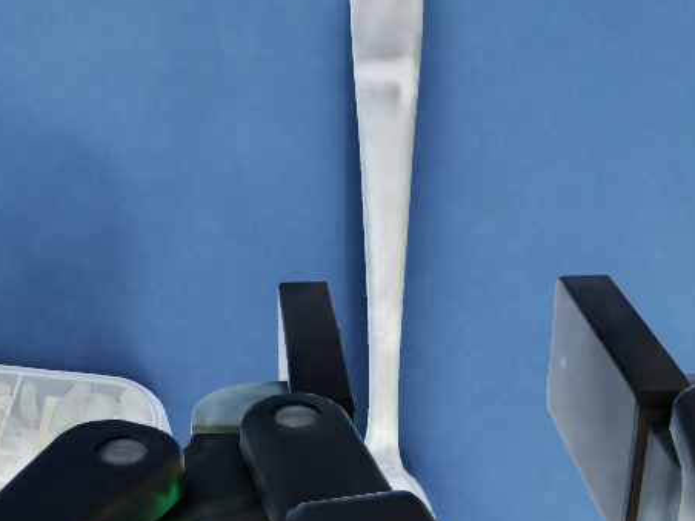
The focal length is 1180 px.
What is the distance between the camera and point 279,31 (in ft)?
0.765

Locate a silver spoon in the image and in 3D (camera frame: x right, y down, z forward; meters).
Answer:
(395, 77), at (0.009, -0.036, 0.235)

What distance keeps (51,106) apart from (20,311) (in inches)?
1.90

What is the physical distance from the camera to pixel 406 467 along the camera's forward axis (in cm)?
28.5

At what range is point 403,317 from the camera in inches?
10.48

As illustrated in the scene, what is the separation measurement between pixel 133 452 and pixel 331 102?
0.134m

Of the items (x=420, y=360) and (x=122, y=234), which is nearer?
(x=122, y=234)

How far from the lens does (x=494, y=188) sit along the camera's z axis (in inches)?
10.02

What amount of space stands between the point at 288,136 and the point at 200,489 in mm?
131

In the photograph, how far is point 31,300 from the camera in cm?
25.3

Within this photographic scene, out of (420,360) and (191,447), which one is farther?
(420,360)

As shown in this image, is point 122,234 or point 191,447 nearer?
point 191,447

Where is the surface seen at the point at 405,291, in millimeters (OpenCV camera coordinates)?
(12, 7, 263)

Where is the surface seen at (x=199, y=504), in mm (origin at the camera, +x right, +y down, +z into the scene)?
(-15, 25, 119)

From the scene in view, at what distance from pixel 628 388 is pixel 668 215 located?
5.12 inches

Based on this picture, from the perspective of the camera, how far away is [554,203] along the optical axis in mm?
258

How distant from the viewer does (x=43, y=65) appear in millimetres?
230

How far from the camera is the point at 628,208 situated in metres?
0.261
